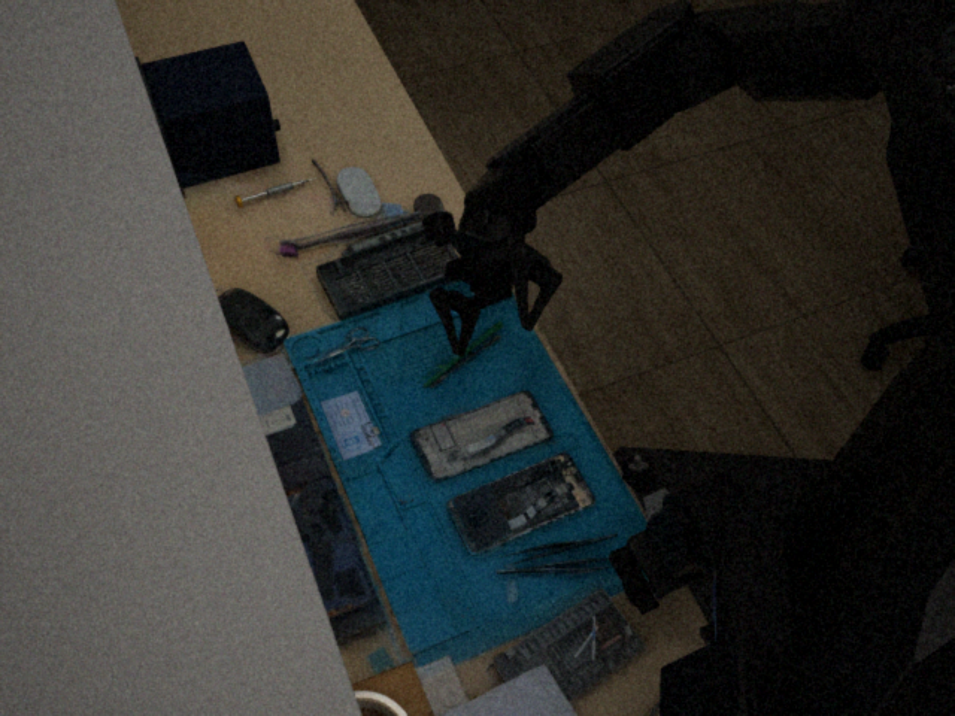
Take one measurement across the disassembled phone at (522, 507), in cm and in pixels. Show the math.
Physical size ≈ 7.6 cm
Edge pixels: (508, 474), (533, 532)
Apparent size = √((533 - 508)² + (532 - 474)²) = 63 px
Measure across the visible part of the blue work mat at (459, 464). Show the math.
Physical size ≈ 30.2 cm
Edge pixels: (352, 509), (583, 414)
Apparent size = √((583 - 352)² + (509 - 414)²) = 250 px
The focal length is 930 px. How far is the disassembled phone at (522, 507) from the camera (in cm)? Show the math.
Depth = focal length · physical size / apparent size = 930 · 7.6 / 63 = 112.2 cm
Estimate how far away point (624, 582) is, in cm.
92.7
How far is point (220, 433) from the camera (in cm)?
50.1
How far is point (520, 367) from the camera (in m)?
1.179
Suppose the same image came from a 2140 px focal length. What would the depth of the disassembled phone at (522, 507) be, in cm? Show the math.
Depth = focal length · physical size / apparent size = 2140 · 7.6 / 63 = 258.2 cm
